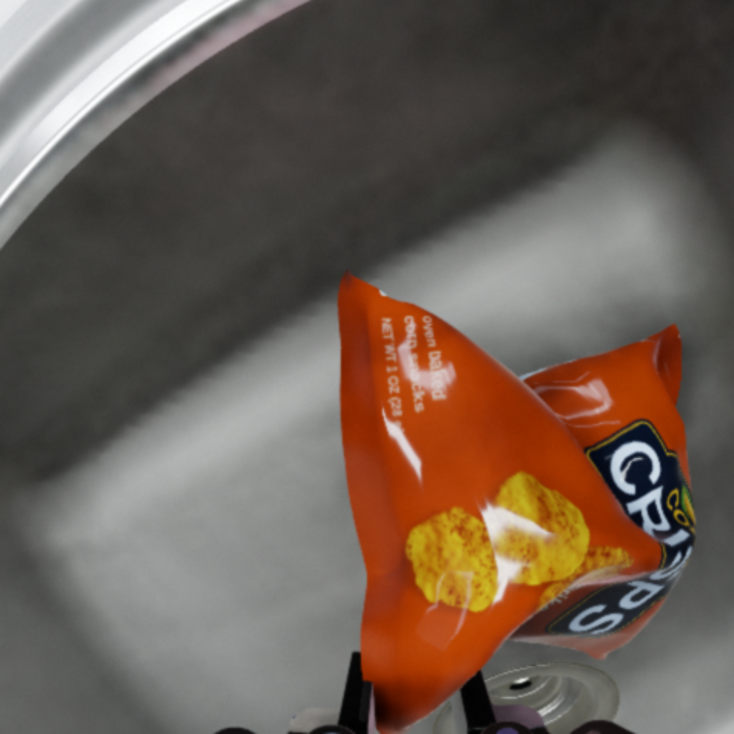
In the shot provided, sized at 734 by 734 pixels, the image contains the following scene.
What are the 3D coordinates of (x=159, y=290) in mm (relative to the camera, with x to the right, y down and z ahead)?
(-63, -23, 121)

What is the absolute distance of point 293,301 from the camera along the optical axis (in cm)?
16.1

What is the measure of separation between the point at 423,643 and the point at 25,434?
18.1cm

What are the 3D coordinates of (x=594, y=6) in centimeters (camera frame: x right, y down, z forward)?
(5.4, -9.0, 7.2)

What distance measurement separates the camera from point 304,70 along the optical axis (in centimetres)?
6.8

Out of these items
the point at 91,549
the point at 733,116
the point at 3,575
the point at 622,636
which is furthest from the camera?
the point at 91,549

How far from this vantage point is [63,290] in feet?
0.296

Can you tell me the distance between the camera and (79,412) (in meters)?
0.165

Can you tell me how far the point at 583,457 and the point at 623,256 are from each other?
0.099m

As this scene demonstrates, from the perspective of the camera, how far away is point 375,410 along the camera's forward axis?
9.8cm

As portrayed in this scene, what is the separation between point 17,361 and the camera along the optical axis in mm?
102

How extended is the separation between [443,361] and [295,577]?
14.1 cm

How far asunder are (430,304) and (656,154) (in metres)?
0.106

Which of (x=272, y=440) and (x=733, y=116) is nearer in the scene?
(x=733, y=116)

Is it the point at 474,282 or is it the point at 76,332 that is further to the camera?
the point at 474,282

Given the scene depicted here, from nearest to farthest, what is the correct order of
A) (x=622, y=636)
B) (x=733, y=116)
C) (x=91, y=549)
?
1. (x=733, y=116)
2. (x=622, y=636)
3. (x=91, y=549)

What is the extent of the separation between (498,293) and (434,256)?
29 millimetres

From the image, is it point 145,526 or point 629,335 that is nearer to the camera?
point 629,335

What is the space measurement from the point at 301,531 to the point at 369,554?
0.103 meters

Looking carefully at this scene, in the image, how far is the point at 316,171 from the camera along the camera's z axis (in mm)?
106

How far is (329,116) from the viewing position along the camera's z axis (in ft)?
0.282

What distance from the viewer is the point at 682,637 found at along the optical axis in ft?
0.529

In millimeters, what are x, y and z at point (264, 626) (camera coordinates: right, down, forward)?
(-54, 130, 191)
